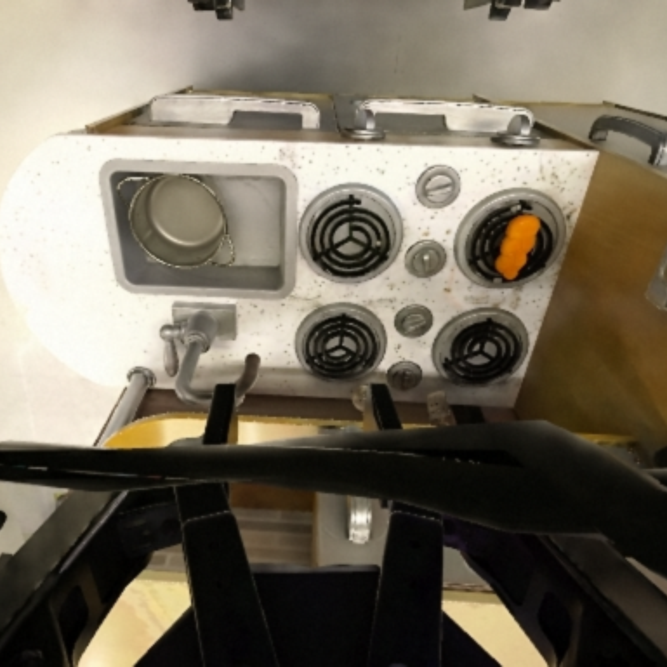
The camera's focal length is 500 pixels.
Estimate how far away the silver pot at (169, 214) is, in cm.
68.6
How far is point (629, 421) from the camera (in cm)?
50.8
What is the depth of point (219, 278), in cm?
72.8
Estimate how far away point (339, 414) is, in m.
0.76
